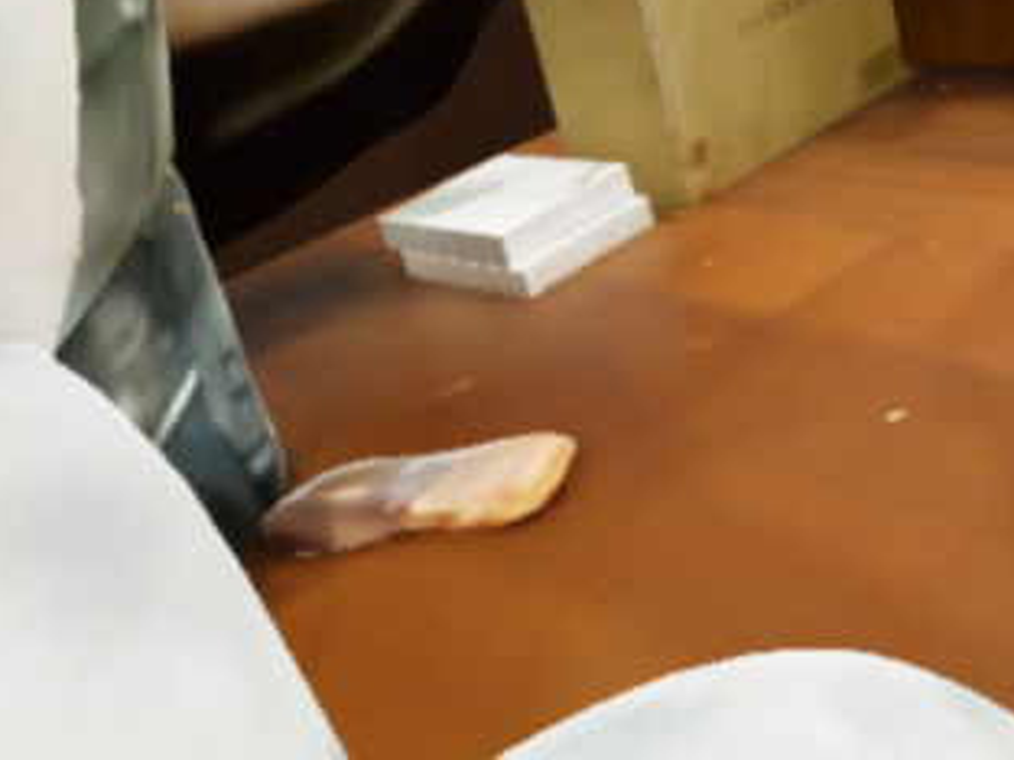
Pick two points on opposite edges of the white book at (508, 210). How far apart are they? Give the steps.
Physical size ≈ 14.4 cm
Edges: (423, 253), (604, 162)
Apparent size = √((604 − 423)² + (253 − 162)²) = 203 px
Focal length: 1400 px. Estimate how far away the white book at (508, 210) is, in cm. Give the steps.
Depth = focal length × physical size / apparent size = 1400 × 14.4 / 203 = 99.3 cm
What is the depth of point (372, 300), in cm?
100.1
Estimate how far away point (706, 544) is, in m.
0.622
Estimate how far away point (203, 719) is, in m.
0.360
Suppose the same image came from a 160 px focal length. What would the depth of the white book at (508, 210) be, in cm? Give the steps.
Depth = focal length × physical size / apparent size = 160 × 14.4 / 203 = 11.3 cm
